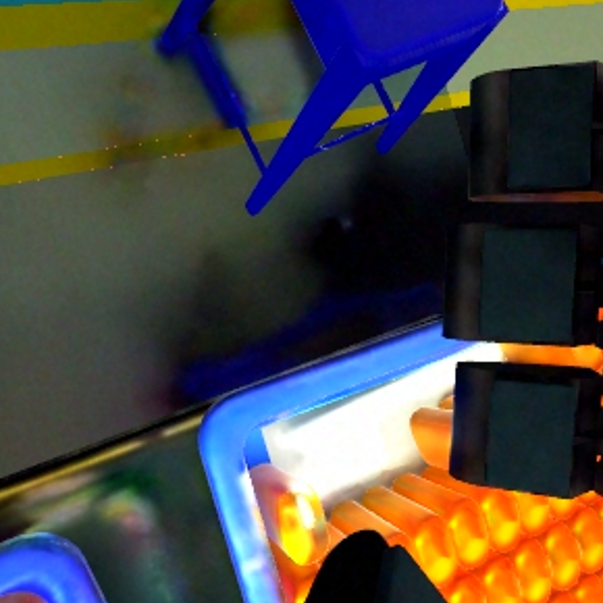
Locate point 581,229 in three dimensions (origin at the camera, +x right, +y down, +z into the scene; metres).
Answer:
(0.055, -0.014, 0.108)

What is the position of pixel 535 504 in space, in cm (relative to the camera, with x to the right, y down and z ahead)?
(14.2, 12.3, 33.1)

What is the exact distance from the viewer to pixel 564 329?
0.107 meters

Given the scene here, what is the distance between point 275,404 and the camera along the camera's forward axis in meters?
0.283

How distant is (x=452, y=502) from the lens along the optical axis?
323 millimetres

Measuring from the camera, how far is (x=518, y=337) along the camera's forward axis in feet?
0.362

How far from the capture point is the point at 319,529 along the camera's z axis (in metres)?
0.289

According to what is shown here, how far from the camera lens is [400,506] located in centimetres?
33.6

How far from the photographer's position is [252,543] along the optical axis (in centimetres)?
27.2

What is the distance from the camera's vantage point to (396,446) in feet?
1.274

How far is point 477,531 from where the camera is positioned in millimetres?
309
